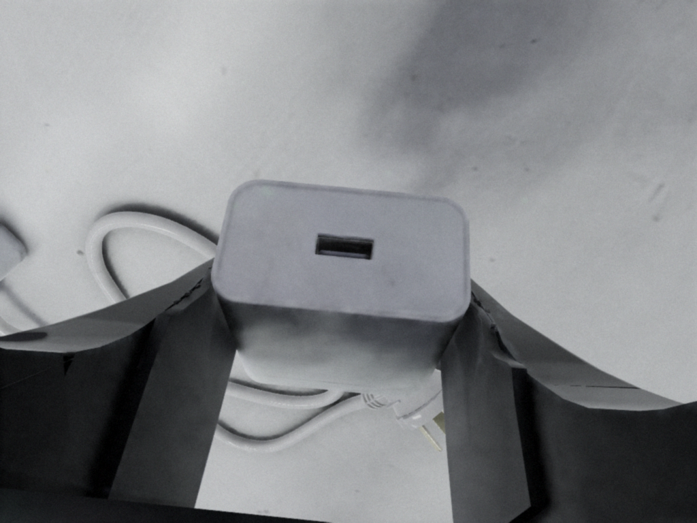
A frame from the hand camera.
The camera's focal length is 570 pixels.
Assess if the point at (367, 431) is at a larger distance from the camera than the point at (457, 357).
(1) No
(2) Yes
Answer:
2
What is the distance between the camera and the white charger plug at (401, 297)?
(1) 117 millimetres
(2) 35 millimetres
(3) 64 millimetres
Answer:
1
I need to know: is the point at (15, 45) over 360 millimetres from the camera?
(1) Yes
(2) No
Answer:
2
How far into the scene is the point at (527, 184), counting from the camera?
(1) 2028 millimetres
(2) 208 millimetres
(3) 949 millimetres
(4) 444 millimetres
Answer:
2
Work out how far the point at (99, 452) is from the camera's viewpoint.
(1) 342 millimetres
(2) 166 millimetres
(3) 81 millimetres
(4) 703 millimetres
Answer:
3
